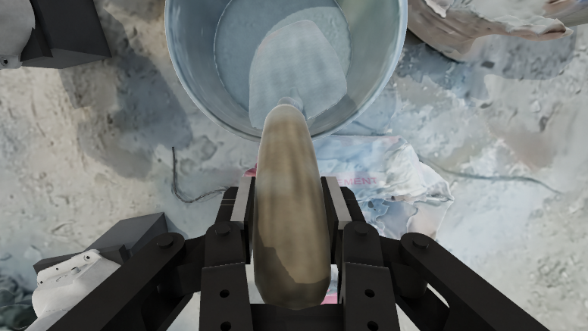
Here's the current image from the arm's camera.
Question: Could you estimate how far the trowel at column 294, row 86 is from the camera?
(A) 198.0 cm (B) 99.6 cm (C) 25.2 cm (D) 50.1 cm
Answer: (C)

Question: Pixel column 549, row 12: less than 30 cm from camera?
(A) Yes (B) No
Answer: (B)

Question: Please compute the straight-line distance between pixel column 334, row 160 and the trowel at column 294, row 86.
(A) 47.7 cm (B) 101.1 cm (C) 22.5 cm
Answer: (A)

